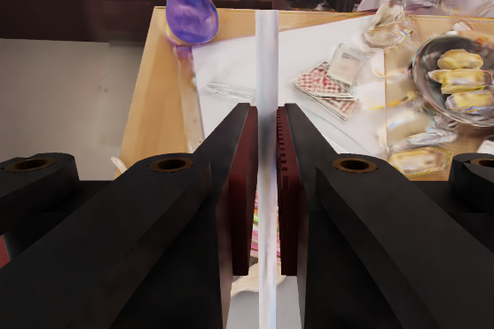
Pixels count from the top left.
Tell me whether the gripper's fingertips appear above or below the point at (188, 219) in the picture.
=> The gripper's fingertips appear above the point at (188, 219) in the picture.
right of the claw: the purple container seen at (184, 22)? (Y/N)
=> N
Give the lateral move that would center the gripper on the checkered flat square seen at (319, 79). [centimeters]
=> Maybe 7 centimeters to the right.
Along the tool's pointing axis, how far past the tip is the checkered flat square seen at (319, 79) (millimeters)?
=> About 324 millimeters, forward only.
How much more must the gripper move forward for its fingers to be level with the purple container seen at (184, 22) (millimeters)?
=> 350 millimeters.
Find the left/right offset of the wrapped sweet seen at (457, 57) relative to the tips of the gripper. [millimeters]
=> Estimate: 245 millimeters to the right.
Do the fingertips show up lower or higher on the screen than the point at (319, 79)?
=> The fingertips are lower in the photo.
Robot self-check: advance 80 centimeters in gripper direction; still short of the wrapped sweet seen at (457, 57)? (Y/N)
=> N
